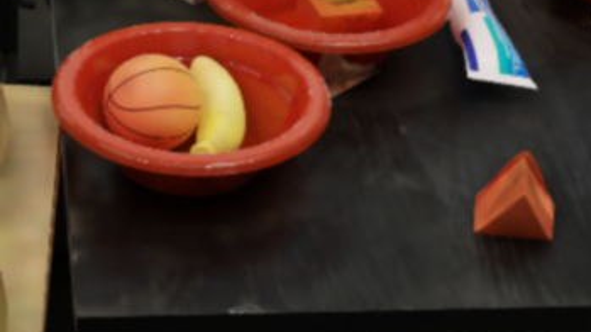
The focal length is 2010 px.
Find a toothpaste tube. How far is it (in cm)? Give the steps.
Pixel: (503, 66)
Endpoints: (458, 43), (499, 22)
Size in pixels = √((499 - 458)² + (43 - 22)²) = 46 px
Real size ≈ 3.4 cm
Distance from the camera = focal length · real size / size in pixels = 2010 · 3.4 / 46 = 148.6 cm
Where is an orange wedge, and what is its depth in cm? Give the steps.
Pixel: (527, 202)
Endpoints: (513, 157), (513, 237)
Size in pixels = 237 - 157 = 80 px
Real size ≈ 5.1 cm
Distance from the camera = focal length · real size / size in pixels = 2010 · 5.1 / 80 = 128.1 cm
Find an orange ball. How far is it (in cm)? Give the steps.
Pixel: (154, 83)
Endpoints: (105, 89), (201, 113)
Size in pixels = √((201 - 105)² + (113 - 89)²) = 99 px
Real size ≈ 6.2 cm
Distance from the camera = focal length · real size / size in pixels = 2010 · 6.2 / 99 = 125.9 cm
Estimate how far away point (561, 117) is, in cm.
141.9
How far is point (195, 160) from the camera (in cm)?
121.2
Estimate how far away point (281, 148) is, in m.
1.237
